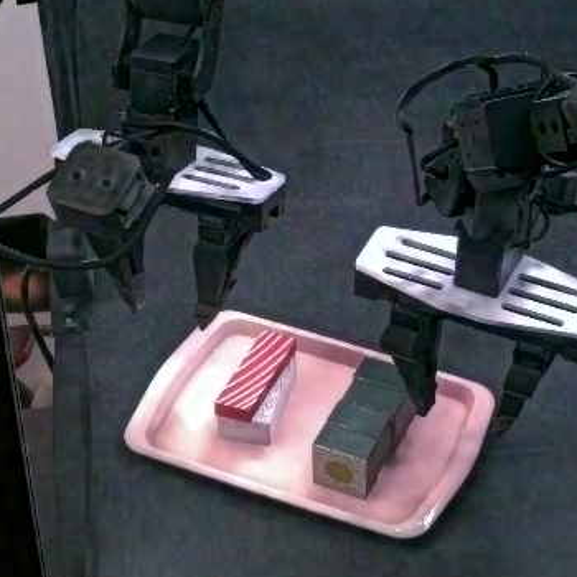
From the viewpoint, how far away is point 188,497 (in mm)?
1257

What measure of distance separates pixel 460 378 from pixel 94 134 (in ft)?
0.971

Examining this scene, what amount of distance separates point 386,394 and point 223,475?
0.392ft

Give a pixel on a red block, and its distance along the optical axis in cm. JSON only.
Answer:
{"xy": [254, 368], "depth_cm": 129.1}

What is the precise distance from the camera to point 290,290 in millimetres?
1406

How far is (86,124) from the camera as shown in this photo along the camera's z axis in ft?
5.117

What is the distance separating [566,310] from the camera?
1.162 meters

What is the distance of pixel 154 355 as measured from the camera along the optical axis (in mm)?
1358

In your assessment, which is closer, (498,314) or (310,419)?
(498,314)

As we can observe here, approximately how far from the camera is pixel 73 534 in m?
1.236

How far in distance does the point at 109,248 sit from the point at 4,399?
646 mm

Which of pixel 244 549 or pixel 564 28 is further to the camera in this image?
pixel 564 28

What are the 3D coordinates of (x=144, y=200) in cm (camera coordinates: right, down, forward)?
(-8.5, -5.2, 114.7)

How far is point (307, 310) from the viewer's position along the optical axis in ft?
4.559

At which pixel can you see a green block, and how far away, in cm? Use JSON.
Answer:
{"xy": [386, 401], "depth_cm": 126.2}

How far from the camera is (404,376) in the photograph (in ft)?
3.966

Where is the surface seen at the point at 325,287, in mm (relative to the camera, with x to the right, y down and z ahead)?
(27, -1, 1408)

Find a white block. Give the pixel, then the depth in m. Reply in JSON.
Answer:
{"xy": [269, 412], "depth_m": 1.278}

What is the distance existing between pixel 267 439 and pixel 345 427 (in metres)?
0.062

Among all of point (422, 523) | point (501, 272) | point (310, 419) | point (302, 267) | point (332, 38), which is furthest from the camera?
point (332, 38)
